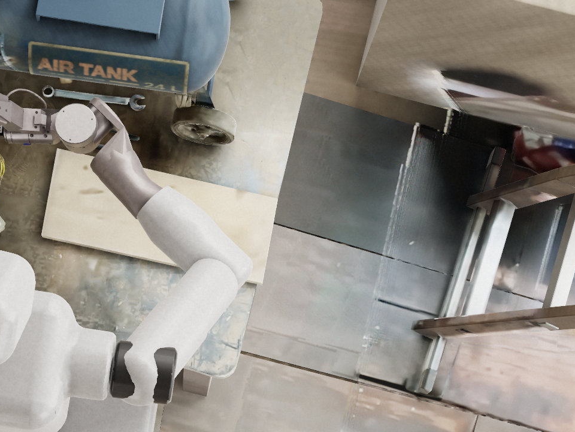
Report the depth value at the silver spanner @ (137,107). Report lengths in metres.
3.06 m.
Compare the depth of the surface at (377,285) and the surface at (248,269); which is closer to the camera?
The surface at (248,269).
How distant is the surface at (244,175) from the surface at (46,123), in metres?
0.43 m.
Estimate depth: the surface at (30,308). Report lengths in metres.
2.33 m.
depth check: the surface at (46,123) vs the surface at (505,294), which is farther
The surface at (505,294).
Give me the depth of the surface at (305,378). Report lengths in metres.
3.69 m.
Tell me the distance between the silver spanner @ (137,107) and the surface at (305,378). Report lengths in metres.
0.88 m.
